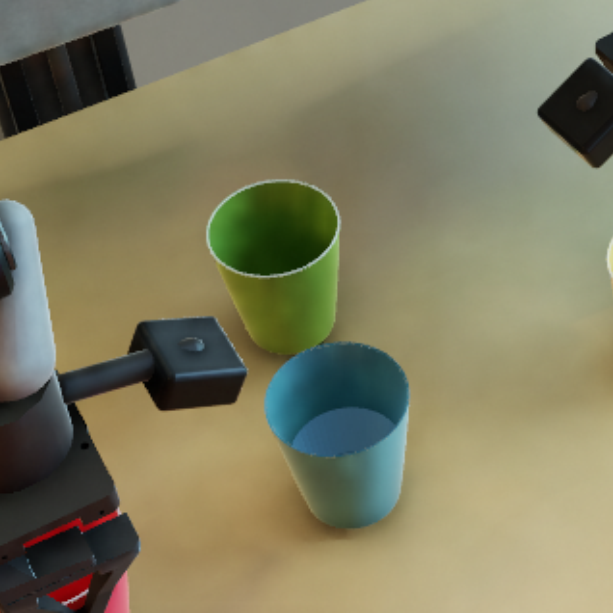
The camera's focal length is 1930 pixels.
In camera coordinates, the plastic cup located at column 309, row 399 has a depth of 107.6 cm.
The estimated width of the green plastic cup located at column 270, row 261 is 6.9 cm.
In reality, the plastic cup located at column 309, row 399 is 7.4 cm wide.
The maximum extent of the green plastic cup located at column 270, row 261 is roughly 10.4 cm.
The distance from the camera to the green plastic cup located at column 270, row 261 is 118.5 cm.
